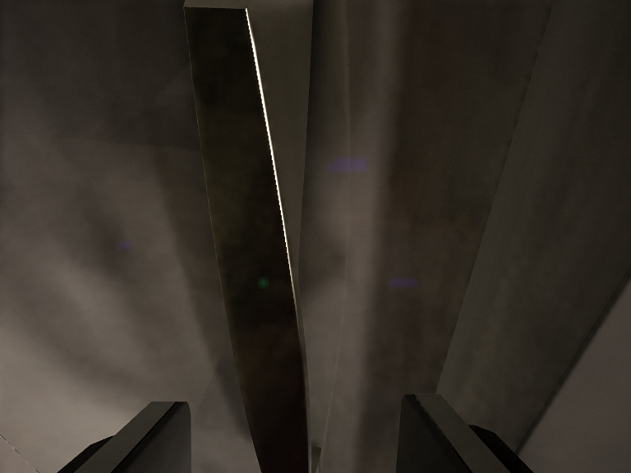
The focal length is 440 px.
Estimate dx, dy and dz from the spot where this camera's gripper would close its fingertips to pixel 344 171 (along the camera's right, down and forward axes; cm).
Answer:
(0.9, -4.9, 0.2)

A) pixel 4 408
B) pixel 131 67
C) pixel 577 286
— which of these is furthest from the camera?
pixel 4 408

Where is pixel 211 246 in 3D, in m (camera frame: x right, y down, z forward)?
(-0.023, 0.002, 0.098)

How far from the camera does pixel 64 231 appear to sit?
4.14 inches

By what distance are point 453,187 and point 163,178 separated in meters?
0.056

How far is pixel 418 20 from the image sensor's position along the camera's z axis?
61 millimetres

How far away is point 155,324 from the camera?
123 millimetres

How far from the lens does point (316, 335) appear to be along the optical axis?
0.112 m

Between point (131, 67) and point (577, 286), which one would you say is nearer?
point (577, 286)

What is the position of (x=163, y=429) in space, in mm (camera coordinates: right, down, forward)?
(-21, 27, 62)

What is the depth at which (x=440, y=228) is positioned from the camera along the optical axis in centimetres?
8.3

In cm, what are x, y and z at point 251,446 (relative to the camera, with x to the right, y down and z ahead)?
(-2.4, 7.8, 16.3)

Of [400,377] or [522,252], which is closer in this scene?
[522,252]

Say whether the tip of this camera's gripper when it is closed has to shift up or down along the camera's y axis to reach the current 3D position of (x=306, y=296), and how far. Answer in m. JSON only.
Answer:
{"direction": "up", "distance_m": 0.023}

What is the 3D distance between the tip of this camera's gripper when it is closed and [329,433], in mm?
73

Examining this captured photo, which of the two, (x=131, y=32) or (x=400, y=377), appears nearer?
(x=131, y=32)

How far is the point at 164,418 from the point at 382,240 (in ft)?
0.162

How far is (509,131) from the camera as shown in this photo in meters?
0.068

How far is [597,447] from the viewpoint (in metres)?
0.063

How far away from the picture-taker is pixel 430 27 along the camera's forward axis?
0.061 m

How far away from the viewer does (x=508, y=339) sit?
0.079m

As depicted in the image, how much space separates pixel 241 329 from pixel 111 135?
1.82 inches

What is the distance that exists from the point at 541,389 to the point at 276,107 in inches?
2.04

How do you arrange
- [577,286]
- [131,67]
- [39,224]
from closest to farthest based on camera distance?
[577,286], [131,67], [39,224]

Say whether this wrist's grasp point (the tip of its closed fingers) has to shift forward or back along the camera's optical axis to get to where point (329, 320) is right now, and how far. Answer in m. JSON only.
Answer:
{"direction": "forward", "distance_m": 0.030}

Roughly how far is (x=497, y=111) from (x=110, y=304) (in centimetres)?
10.7
